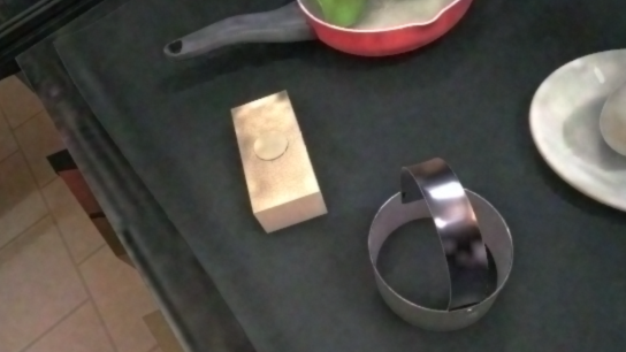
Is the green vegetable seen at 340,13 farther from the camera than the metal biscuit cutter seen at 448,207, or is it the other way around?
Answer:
The green vegetable is the farther one.
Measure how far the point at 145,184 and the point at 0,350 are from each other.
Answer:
1.143 m or so.
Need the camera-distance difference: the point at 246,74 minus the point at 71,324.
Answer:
Depth difference is -0.765 m.
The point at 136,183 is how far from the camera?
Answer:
0.264 m from the camera.
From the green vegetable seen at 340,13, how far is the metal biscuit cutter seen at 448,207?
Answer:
About 0.184 m, straight-line.
